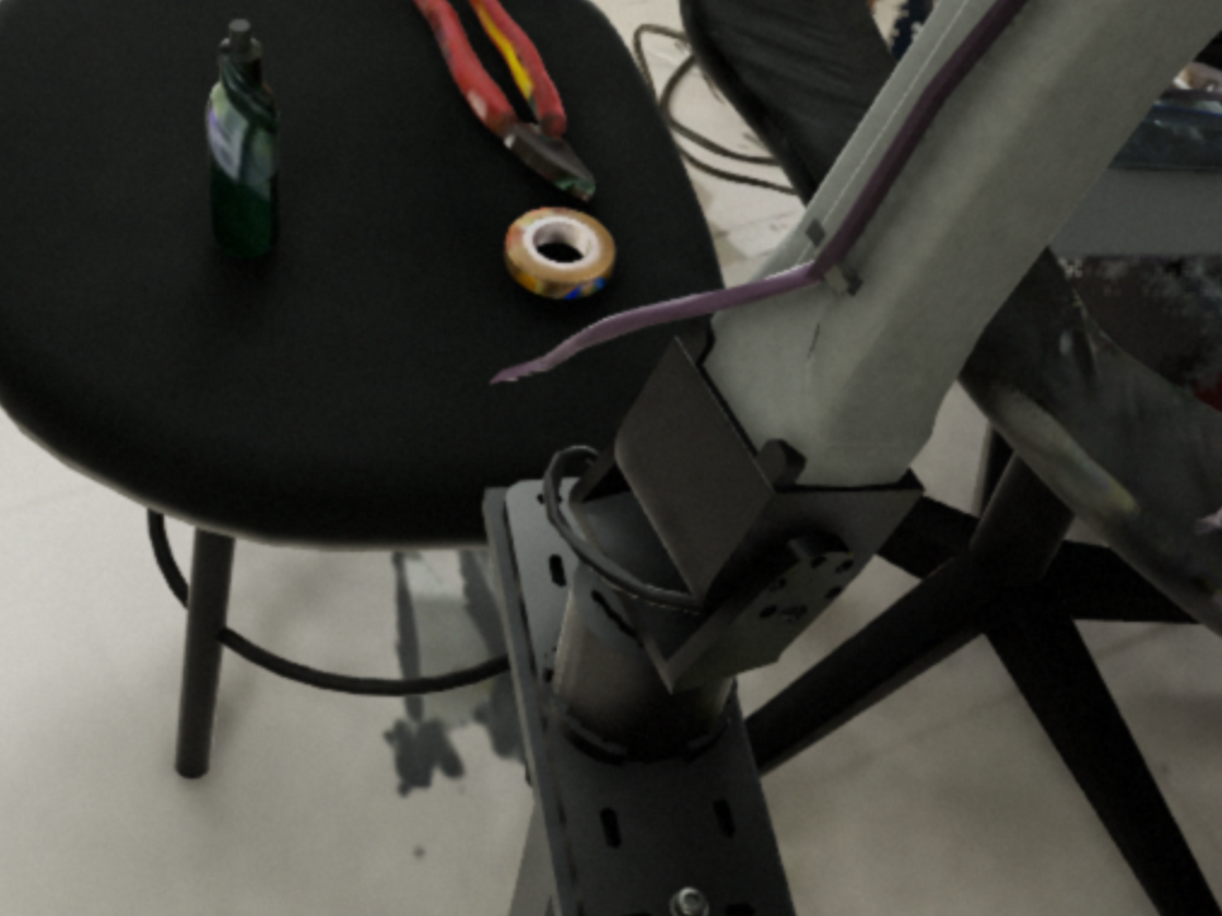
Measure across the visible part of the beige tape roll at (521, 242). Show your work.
True size ≈ 5.1 cm
Edges: (504, 253), (614, 253)
Apparent size = 614 - 504 = 110 px
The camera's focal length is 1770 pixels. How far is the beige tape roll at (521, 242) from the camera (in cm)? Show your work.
Distance from the camera = focal length * true size / apparent size = 1770 * 5.1 / 110 = 82.1 cm
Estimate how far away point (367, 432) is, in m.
0.737
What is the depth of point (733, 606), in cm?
53.9
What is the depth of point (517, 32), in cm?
89.4
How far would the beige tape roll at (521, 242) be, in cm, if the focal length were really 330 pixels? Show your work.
Distance from the camera = focal length * true size / apparent size = 330 * 5.1 / 110 = 15.3 cm
